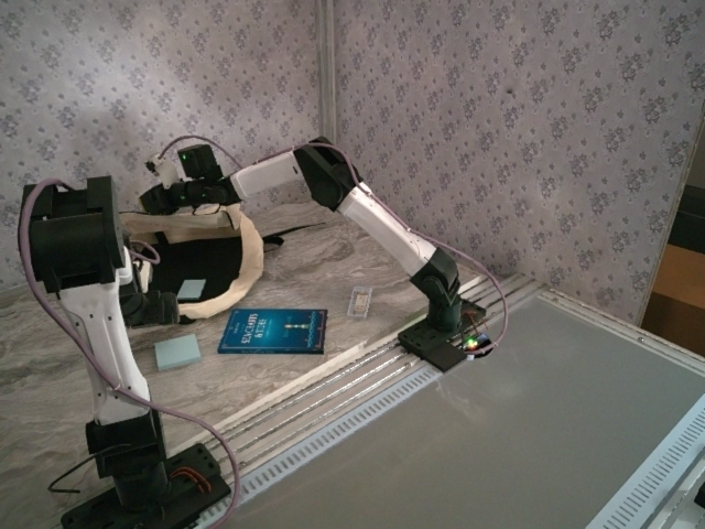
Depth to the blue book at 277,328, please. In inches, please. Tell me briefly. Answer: In this image, the depth of the blue book at 277,328 is roughly 42.0 inches.
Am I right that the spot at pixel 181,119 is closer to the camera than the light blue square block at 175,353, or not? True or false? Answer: false
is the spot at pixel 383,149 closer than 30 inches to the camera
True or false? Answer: false
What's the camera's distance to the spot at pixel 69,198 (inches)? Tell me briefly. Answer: The range from the camera to the spot at pixel 69,198 is 24.1 inches.
